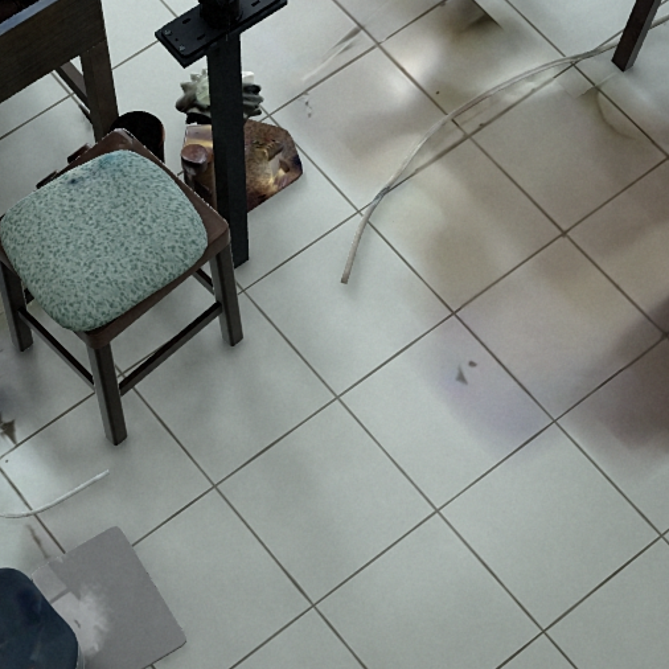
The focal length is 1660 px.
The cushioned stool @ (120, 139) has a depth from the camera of 302 centimeters.
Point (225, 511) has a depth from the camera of 318 centimeters.
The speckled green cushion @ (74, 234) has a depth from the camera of 287 centimeters.
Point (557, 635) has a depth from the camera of 309 centimeters.
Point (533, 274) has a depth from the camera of 343 centimeters.
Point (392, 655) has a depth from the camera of 306 centimeters.
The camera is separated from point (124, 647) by 305 centimeters.
